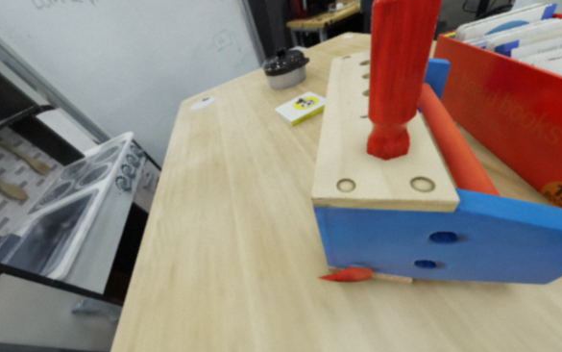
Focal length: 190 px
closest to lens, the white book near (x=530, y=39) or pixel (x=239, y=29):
The white book near (x=530, y=39)
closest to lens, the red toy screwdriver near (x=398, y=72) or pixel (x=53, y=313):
The red toy screwdriver near (x=398, y=72)
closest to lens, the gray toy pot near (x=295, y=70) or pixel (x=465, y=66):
Pixel (x=465, y=66)
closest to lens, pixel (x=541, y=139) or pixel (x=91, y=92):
Pixel (x=541, y=139)
